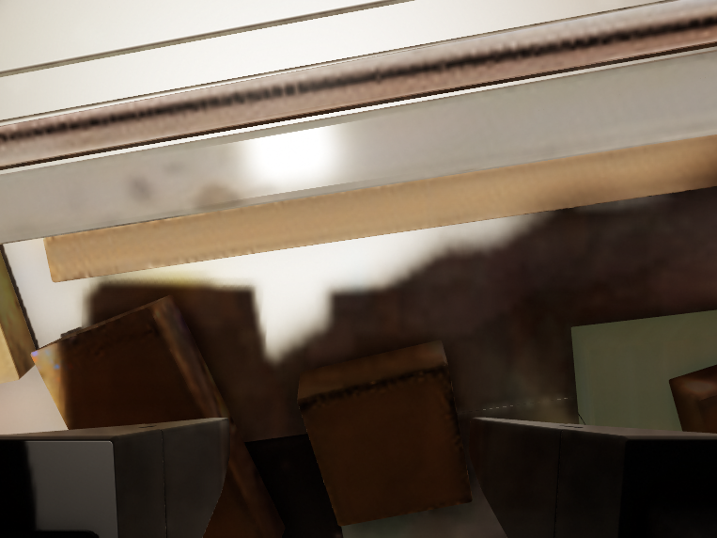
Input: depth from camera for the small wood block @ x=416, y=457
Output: About 0.202 m.
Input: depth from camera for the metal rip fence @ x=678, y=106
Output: About 0.148 m.
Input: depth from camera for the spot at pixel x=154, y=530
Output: About 0.115 m.
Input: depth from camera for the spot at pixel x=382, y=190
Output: About 0.183 m.
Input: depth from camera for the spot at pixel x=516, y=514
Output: About 0.142 m.
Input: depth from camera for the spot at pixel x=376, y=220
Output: About 0.185 m.
